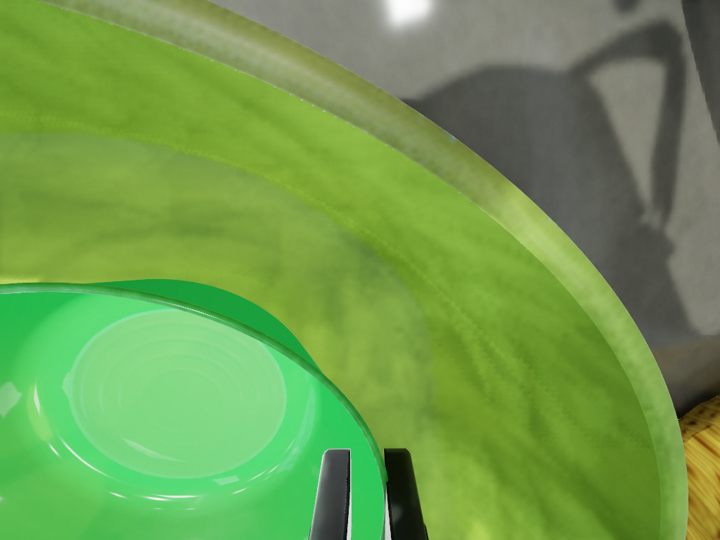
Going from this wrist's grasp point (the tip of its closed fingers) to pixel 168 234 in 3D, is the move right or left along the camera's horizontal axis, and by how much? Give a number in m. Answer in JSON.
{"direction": "left", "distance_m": 0.053}

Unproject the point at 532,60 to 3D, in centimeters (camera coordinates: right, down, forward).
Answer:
(5.6, -6.8, 11.3)

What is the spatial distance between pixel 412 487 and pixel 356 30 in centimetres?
11.9

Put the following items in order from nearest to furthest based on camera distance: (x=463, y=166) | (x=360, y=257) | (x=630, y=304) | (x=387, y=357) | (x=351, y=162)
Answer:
1. (x=463, y=166)
2. (x=351, y=162)
3. (x=360, y=257)
4. (x=387, y=357)
5. (x=630, y=304)

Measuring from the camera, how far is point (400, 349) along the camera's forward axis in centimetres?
11.2

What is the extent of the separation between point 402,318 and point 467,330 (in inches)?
0.87

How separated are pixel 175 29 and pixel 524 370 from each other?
7.9cm

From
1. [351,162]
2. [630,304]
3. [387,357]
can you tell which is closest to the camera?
[351,162]

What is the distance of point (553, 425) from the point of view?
7.3 centimetres

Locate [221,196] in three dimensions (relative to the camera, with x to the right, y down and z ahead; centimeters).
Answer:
(-3.3, -1.8, 8.4)

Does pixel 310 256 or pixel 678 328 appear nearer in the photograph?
pixel 310 256

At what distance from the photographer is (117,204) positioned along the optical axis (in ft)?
0.273

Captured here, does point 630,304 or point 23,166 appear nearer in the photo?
point 23,166

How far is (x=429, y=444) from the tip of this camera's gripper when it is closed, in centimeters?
3.2

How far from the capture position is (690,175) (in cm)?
14.0

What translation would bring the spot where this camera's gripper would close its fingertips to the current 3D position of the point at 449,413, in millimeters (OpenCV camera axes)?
(26, -11, 16)

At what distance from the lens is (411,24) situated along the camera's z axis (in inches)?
4.07

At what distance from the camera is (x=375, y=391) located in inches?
4.86

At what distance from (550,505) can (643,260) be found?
117 millimetres

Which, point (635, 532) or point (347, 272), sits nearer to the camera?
point (635, 532)

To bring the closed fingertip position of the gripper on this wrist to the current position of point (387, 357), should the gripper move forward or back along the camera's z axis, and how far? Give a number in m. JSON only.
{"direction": "forward", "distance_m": 0.024}

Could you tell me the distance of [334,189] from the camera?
71 mm

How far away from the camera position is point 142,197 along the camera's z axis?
0.271 feet

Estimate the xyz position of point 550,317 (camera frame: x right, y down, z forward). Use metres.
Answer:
(0.027, 0.007, 0.050)

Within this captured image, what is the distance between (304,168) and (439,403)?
83 millimetres

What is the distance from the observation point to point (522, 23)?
4.30 inches

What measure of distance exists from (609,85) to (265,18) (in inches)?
4.50
